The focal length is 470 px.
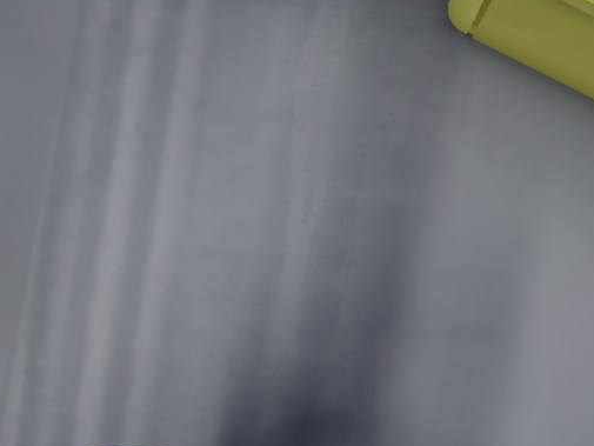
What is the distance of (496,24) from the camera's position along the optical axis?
21.3cm

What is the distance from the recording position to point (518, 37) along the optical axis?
21.4 cm

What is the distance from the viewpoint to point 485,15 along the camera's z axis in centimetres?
21.2

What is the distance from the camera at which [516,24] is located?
205mm

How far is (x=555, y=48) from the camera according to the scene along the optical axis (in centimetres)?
20.7

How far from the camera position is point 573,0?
6.76 inches
